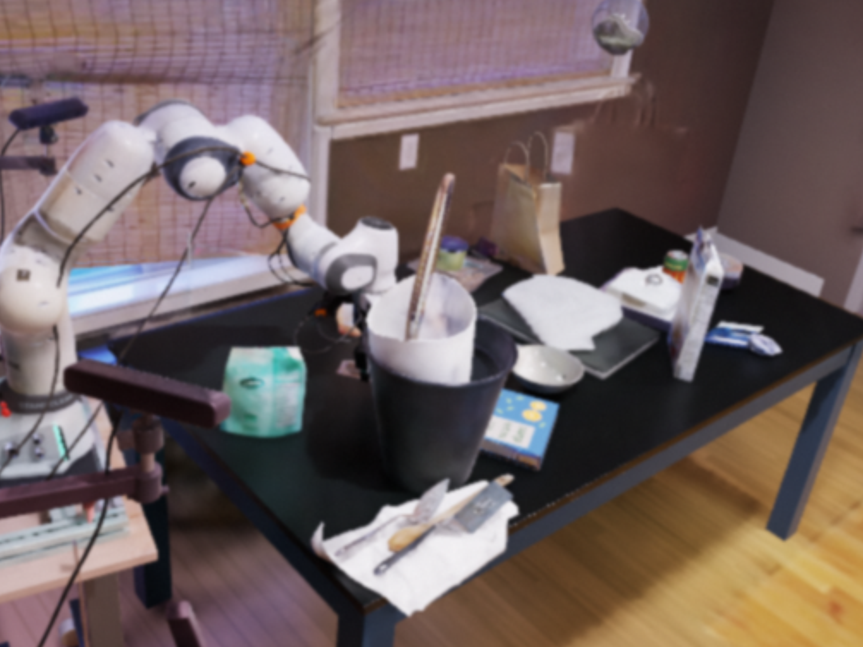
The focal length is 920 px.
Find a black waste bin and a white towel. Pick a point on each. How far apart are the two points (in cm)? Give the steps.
Black waste bin: at (431, 435), depth ≈ 158.2 cm
White towel: at (572, 320), depth ≈ 223.6 cm
Offset in the image plane ≈ 37.2 cm
Depth offset = 223.6 - 158.2 = 65.4 cm
Distance = √(offset in the image plane² + depth offset²) = √(37.2² + 65.4²) = 75.2 cm
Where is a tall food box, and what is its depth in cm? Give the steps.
Location: (685, 323)
Opposite edges: (675, 377), (713, 242)
Size in the image = √((713 - 675)² + (377 - 242)²) = 140 px
Physical size ≈ 32.7 cm
Distance = focal length × physical size / size in the image = 920 × 32.7 / 140 = 214.9 cm
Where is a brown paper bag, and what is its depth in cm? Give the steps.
Location: (515, 225)
Opposite edges: (494, 210), (558, 208)
Size in the image = √((558 - 494)² + (210 - 208)²) = 64 px
Physical size ≈ 18.5 cm
Distance = focal length × physical size / size in the image = 920 × 18.5 / 64 = 265.9 cm
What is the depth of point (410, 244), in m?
3.342
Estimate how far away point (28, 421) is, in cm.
154.0
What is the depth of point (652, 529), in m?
2.825
